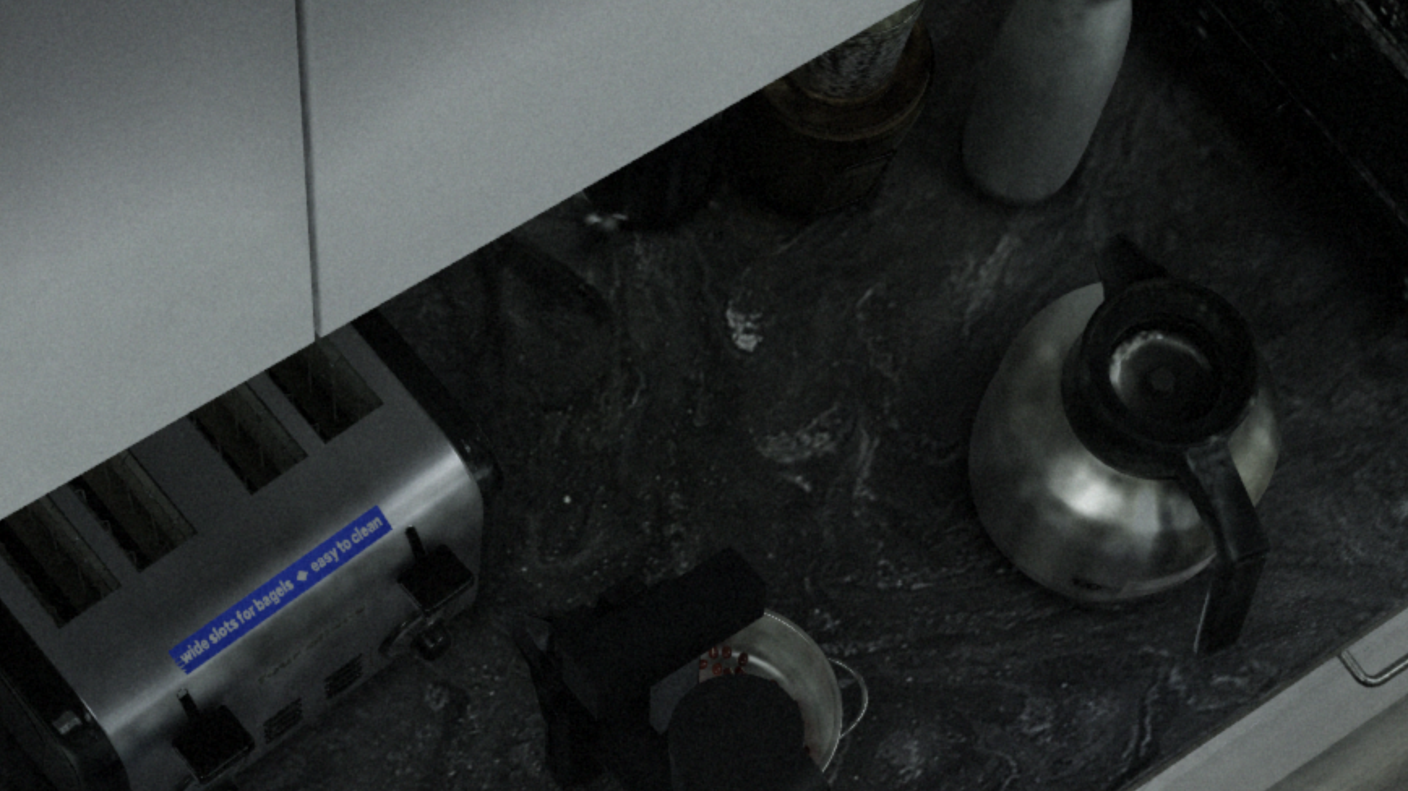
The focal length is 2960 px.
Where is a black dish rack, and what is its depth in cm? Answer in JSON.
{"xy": [1329, 107], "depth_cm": 170.6}
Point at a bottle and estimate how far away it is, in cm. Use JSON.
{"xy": [1001, 154], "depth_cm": 170.6}
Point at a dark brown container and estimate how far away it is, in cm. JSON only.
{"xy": [808, 151], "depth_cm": 164.9}
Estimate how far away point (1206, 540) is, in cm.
159.7
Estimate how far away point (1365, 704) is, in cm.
230.8
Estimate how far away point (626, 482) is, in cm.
167.9
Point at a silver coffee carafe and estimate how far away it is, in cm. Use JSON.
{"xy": [1124, 488], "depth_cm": 157.5}
